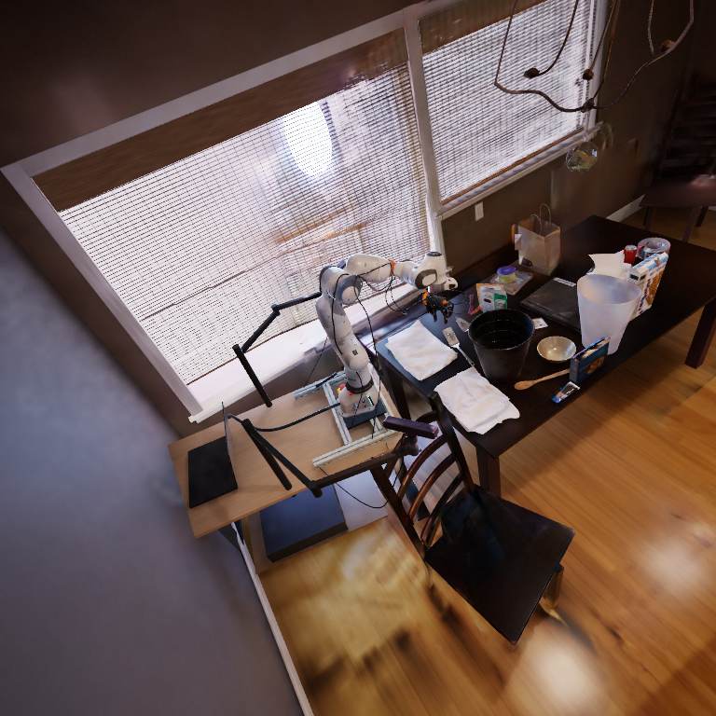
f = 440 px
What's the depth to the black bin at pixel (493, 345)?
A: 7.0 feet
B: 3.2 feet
A
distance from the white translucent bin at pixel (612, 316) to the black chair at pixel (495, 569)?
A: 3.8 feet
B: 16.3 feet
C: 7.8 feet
A
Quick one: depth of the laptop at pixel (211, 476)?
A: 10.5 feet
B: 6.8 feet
B
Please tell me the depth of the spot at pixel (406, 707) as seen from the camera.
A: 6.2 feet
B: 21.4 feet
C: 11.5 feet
A
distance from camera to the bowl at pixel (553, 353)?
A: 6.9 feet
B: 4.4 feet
A
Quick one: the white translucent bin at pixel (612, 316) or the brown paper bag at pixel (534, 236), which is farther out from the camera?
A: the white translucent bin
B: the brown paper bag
B
